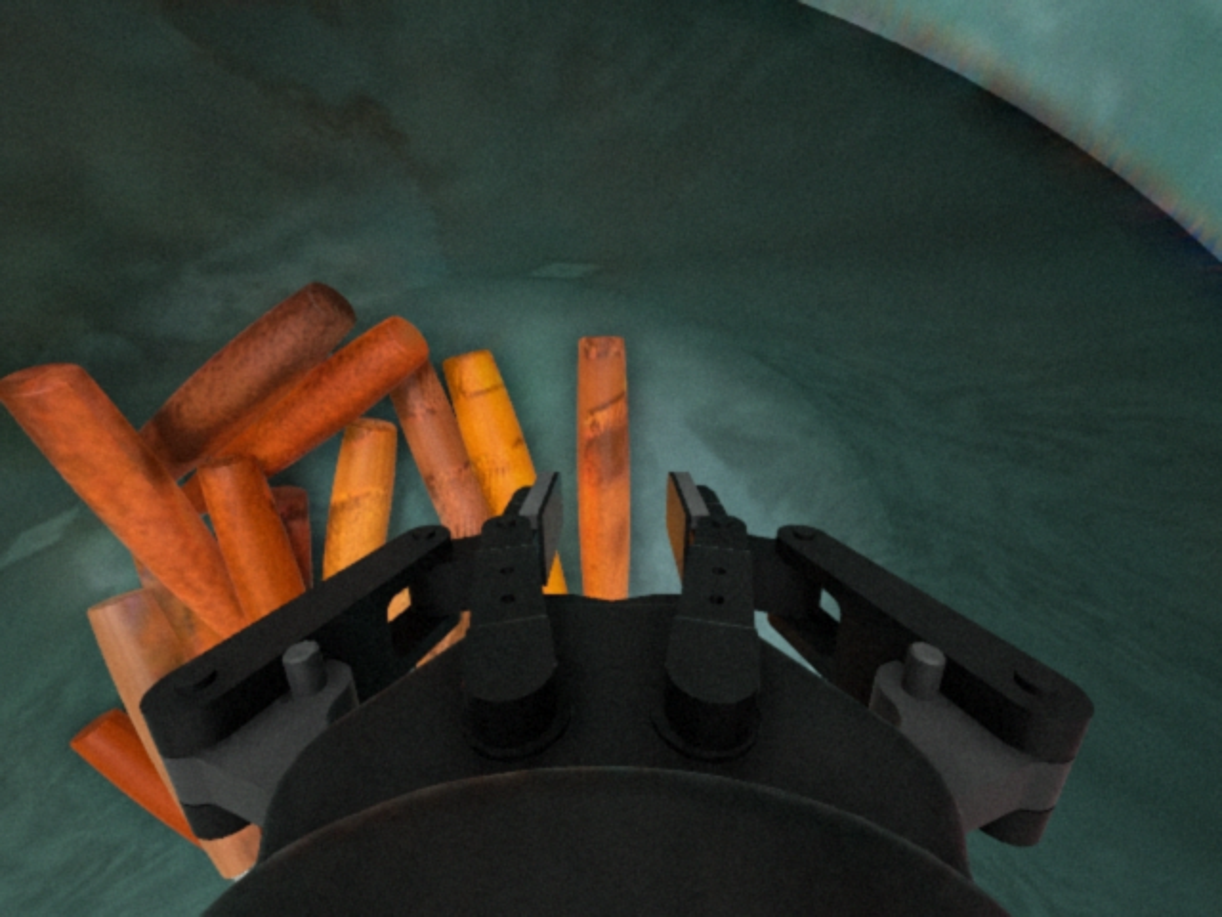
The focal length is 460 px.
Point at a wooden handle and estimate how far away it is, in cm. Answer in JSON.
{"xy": [600, 560], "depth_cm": 24.0}
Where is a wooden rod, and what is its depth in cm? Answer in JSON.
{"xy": [77, 438], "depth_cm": 16.8}
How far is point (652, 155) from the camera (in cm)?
12.1
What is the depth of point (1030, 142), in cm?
7.9
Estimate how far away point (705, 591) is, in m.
0.079
